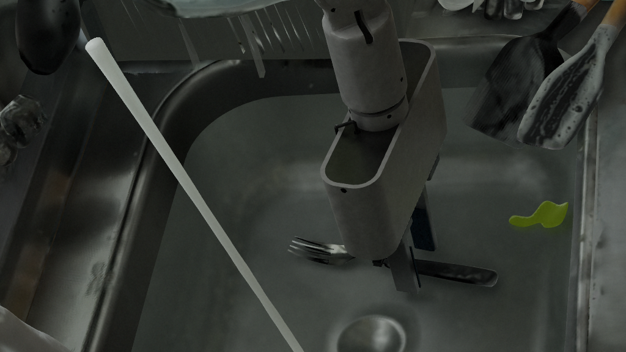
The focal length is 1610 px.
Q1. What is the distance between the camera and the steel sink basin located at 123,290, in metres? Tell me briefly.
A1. 1.28 meters or so.

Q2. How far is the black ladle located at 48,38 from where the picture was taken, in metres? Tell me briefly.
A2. Estimated at 1.30 meters.

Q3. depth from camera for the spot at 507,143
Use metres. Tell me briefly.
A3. 1.33 meters, roughly.

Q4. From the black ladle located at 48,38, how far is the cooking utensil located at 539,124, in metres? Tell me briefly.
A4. I'd say 0.40 meters.

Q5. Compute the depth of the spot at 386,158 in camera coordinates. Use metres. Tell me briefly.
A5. The depth is 1.21 meters.

